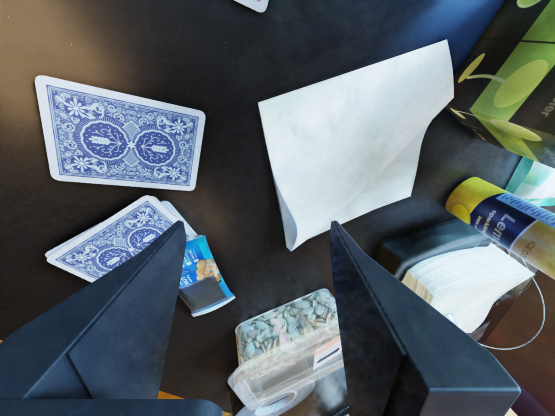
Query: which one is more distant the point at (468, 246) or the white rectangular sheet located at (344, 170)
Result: point at (468, 246)
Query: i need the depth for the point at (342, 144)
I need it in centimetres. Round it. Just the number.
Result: 22
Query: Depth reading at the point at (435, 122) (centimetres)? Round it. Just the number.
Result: 25
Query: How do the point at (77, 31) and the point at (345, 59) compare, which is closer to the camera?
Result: point at (77, 31)
